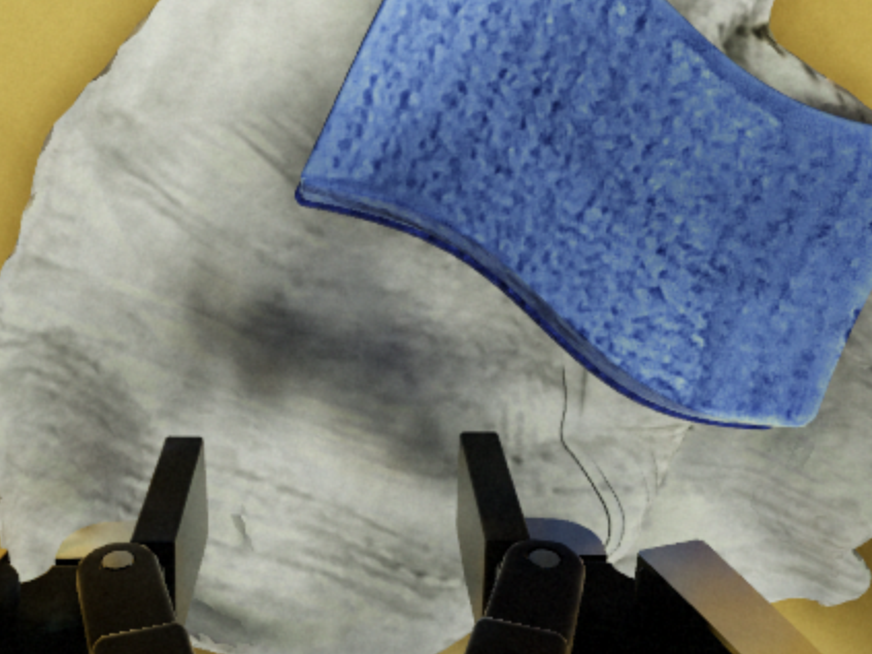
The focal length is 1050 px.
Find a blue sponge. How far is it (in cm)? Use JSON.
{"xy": [598, 178], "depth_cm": 20.0}
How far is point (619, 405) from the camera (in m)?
0.22
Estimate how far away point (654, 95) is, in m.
0.20
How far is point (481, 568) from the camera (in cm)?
16.8
